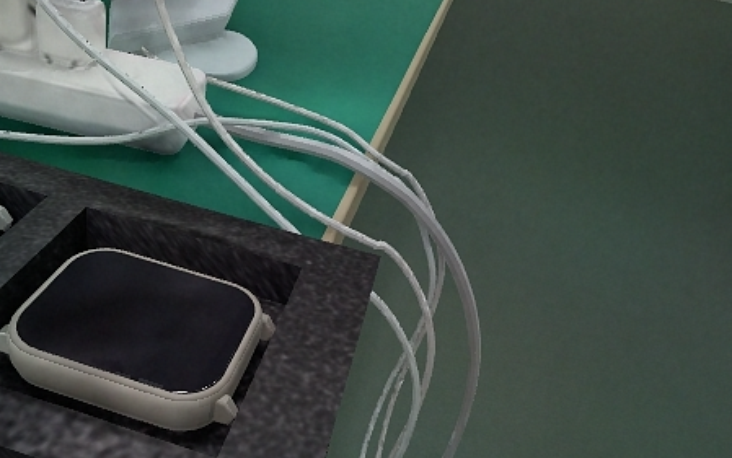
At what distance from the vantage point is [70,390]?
0.403 ft

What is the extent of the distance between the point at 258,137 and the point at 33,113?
118 millimetres

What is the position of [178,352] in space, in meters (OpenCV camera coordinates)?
(-0.038, 0.025, 0.128)

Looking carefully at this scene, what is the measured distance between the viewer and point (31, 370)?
122 millimetres

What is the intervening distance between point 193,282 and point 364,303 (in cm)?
4.0

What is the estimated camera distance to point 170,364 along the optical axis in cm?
12.5

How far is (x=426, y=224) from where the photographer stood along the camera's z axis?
1.235 ft

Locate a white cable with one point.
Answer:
[173,43]

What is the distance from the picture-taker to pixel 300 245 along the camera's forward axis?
16.6cm

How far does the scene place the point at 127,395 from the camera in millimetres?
120

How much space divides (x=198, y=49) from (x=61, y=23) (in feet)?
0.66

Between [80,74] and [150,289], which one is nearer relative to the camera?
[150,289]

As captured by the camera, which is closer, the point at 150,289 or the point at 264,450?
the point at 264,450

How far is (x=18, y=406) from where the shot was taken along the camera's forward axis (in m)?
0.11

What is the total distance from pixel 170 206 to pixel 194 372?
0.190ft

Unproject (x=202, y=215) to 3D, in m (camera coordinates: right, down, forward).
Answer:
(-0.043, -0.003, 0.168)

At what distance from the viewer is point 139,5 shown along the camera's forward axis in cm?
42.7

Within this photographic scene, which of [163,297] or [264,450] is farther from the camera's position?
[163,297]

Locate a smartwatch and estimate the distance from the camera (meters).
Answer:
[132,349], 0.126 meters
